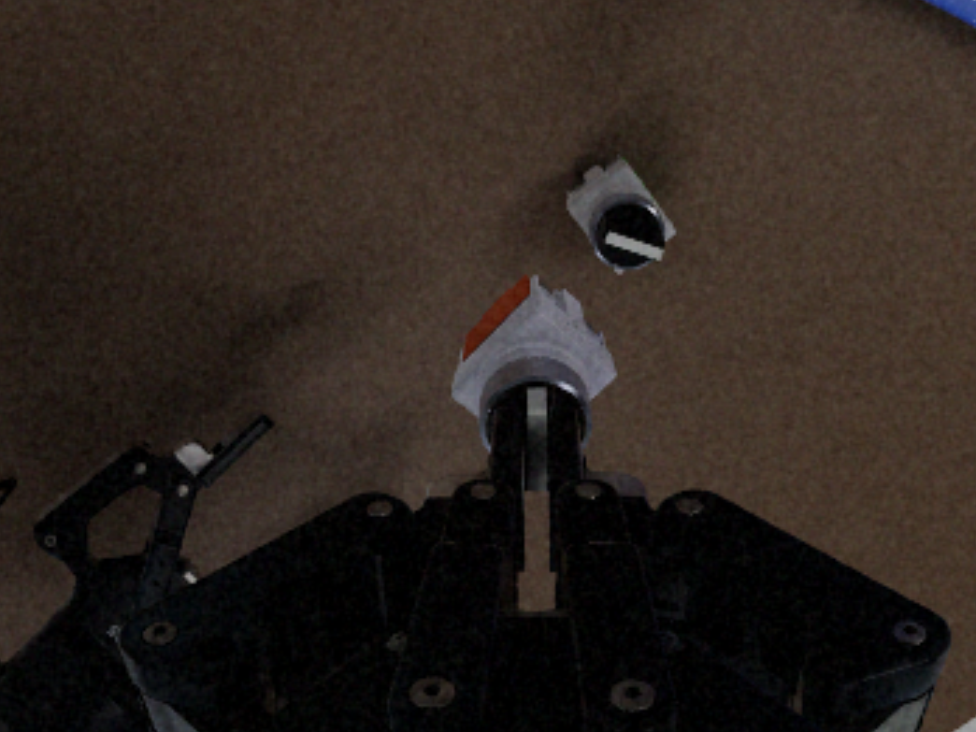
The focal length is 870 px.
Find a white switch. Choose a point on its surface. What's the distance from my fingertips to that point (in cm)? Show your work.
Where the fingertips would meet: at (535, 442), depth ≈ 20.5 cm
White switch: at (624, 203), depth ≈ 30.9 cm
Forward = object depth − fingertip depth = 30.9 − 20.5 = 10.4 cm
Right of the fingertips ≈ 3.1 cm
Down from the fingertips ≈ -7.3 cm
Straight-line distance = √(forward² + right² + down²) = √(10.4² + 3.1² + (-7.3)²) = 13.1 cm
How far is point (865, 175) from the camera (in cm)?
36.4
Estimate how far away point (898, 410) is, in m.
0.407
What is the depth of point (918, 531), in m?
0.435
